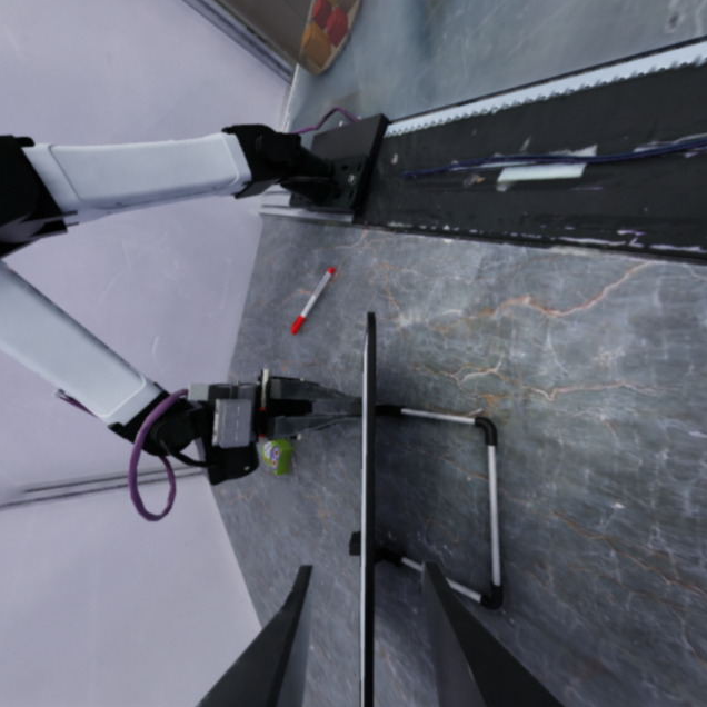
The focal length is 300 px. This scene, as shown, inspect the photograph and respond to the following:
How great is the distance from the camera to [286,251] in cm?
59.7

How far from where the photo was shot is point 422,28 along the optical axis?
14.68 inches

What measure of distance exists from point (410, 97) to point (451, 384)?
14.46 inches

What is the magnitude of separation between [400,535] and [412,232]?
350 mm

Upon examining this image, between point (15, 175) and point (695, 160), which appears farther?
point (15, 175)

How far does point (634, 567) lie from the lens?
7.60 inches

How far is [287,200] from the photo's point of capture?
0.610m

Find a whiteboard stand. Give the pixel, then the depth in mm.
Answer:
(487,603), 244 mm

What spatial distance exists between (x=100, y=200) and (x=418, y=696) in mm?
576

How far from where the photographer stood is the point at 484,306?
284 millimetres

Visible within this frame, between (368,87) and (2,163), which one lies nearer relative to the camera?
(2,163)

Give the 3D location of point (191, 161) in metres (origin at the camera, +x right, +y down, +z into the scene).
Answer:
(-0.179, -0.213, 0.328)

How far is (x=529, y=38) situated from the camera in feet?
0.894

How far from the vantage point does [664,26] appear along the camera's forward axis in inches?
8.06

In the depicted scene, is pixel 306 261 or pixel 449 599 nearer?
pixel 449 599

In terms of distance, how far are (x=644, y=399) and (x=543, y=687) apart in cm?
19.2

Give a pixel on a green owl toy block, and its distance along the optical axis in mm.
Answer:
[280, 459], 502 mm

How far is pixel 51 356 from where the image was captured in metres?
0.269

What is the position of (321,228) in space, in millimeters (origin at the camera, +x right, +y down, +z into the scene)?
(-54, -214, 508)
